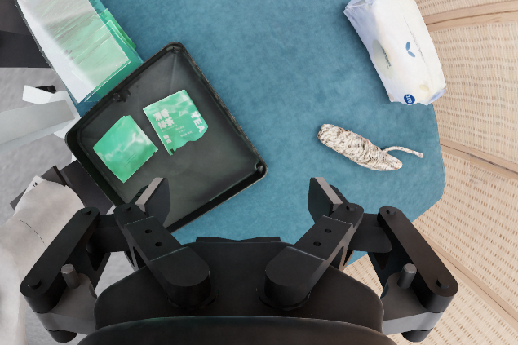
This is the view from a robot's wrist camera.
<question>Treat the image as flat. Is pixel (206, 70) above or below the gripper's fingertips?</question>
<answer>Pixel (206, 70) appears above the gripper's fingertips in the image.</answer>
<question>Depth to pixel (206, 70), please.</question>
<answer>Roughly 16.3 inches from the viewpoint.</answer>
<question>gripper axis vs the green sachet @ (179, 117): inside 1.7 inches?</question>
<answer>no</answer>
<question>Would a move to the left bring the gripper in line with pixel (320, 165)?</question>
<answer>no</answer>
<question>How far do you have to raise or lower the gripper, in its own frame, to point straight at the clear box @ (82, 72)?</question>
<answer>Around 3.5 inches up, I think.</answer>
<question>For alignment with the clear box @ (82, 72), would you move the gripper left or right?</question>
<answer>I'd say left.</answer>
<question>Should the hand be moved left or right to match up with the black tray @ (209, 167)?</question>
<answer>Left.</answer>
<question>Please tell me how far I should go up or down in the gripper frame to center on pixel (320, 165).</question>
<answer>The TCP, moving up or down in the end effector's frame to center on pixel (320, 165), needs to go 3.7 inches down.</answer>
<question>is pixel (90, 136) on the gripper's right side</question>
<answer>no</answer>
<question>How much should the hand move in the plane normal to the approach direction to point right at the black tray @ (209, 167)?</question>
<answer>The gripper should go 2.2 inches left and 3.5 inches down.</answer>
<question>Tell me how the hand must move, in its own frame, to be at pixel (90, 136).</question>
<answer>Measured from the fingertips in gripper coordinates, pixel (90, 136) lies 10.9 inches left, 0.9 inches down and 10.3 inches forward.</answer>
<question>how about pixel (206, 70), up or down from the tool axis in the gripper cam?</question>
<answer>Move up in the image.</answer>
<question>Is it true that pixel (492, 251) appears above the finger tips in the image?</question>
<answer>No.</answer>
